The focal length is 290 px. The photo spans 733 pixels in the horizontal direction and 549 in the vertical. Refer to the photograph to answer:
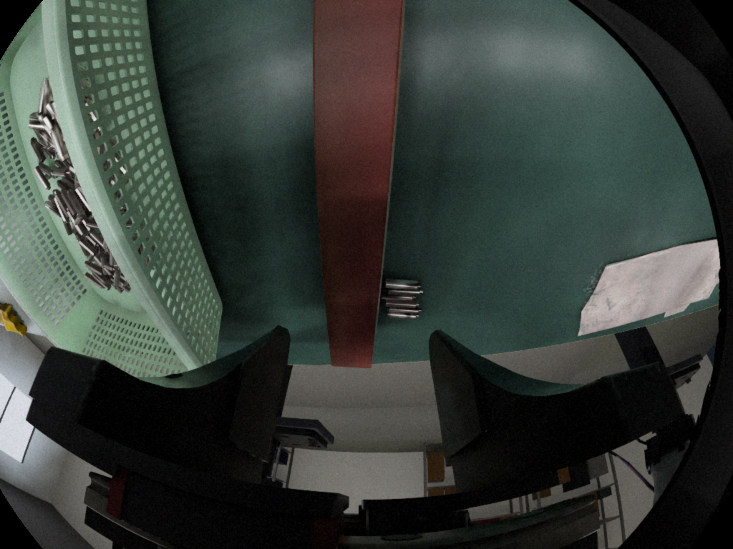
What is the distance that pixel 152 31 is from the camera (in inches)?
3.00

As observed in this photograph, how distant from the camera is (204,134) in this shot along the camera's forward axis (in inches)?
4.59

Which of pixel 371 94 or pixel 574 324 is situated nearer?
pixel 371 94

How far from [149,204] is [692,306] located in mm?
464

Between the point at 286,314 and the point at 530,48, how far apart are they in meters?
0.213

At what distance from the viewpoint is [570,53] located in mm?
78

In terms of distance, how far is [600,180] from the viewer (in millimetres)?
117

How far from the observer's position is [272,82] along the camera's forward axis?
4.00 inches

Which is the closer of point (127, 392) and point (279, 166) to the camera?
point (127, 392)

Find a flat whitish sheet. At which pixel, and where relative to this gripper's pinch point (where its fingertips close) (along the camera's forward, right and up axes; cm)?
(663, 286), offset (1.6, 25.8, 1.6)

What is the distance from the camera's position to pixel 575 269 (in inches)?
6.24

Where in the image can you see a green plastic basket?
(162, 207)

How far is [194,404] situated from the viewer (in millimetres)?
60

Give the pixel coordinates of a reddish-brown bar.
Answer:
(352,63)

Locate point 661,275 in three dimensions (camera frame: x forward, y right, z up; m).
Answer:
(0.151, 0.240, -0.001)

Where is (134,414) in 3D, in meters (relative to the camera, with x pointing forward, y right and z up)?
(0.038, -0.043, -0.026)

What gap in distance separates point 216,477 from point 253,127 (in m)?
0.133

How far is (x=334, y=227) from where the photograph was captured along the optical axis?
4.31 inches

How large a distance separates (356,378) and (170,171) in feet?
5.924

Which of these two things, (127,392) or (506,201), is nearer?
(127,392)
